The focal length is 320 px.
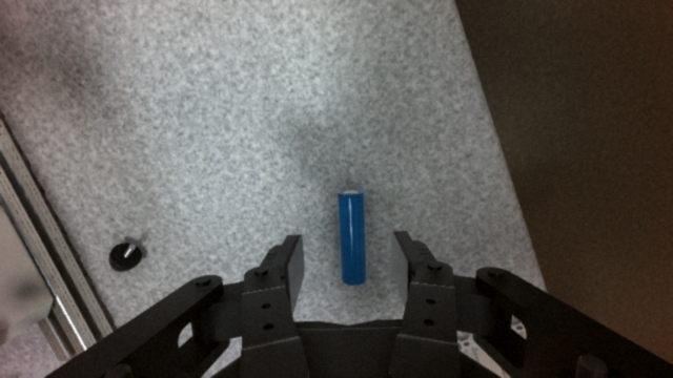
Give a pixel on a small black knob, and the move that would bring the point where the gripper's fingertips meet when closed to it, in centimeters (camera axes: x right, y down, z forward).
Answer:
[127,258], offset (-15.2, 1.7, 7.3)

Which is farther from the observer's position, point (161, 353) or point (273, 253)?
point (273, 253)

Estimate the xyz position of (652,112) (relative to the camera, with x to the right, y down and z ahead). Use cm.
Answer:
(89.6, -21.6, 91.1)

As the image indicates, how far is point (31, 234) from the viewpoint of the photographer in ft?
0.702

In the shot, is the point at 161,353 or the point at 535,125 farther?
the point at 535,125

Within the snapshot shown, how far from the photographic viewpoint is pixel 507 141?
3.082ft

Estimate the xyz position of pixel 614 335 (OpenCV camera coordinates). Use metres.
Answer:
(0.064, 0.034, 0.074)

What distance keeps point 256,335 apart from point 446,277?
6.3cm

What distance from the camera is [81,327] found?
0.747 feet

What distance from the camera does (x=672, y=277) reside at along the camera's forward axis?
1.015m

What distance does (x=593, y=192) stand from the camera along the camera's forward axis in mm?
965

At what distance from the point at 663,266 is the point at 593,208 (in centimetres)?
30.7

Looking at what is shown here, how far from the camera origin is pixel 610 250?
3.287 feet

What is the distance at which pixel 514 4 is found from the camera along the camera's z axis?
33.94 inches

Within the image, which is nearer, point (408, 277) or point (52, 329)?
point (408, 277)

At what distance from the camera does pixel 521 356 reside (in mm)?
95

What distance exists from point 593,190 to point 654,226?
0.229 m

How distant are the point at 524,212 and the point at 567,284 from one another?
28.9 centimetres
